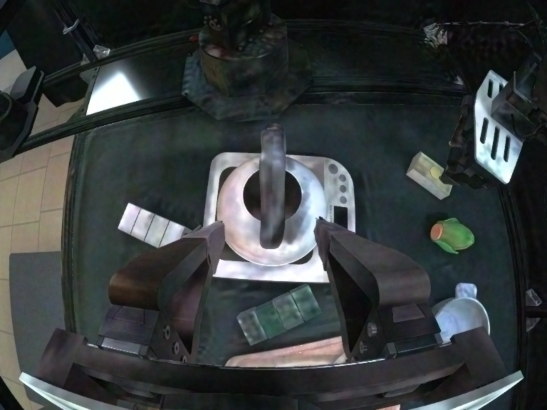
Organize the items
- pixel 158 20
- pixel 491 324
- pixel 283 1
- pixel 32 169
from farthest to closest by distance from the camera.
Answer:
pixel 32 169 → pixel 283 1 → pixel 158 20 → pixel 491 324

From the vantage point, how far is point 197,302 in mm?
112

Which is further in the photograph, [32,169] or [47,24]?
[32,169]

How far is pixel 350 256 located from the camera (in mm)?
97

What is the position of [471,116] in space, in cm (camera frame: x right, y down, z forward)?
(38.3, -17.1, 38.8)

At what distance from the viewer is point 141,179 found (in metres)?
0.35

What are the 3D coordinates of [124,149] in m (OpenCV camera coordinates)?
(-0.235, -0.087, 0.364)

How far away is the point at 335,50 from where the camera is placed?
1.383 ft

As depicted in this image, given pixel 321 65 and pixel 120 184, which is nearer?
pixel 120 184

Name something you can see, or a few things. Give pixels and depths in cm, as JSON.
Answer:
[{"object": "white segmented block", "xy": [129, 213], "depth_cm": 29.9}, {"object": "dark green segmented block", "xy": [293, 313], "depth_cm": 27.1}, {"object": "rectangular block", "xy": [427, 171], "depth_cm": 33.1}, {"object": "white toy kettle", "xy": [278, 226], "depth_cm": 19.1}]

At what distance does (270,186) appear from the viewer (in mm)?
186

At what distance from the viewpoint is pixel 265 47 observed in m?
0.30

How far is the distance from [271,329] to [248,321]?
0.03m

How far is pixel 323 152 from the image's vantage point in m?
0.36

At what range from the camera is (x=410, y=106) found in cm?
38.8

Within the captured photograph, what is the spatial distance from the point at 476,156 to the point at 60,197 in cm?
166.2

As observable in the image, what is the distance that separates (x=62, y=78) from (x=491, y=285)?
0.93m

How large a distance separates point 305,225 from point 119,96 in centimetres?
40.8
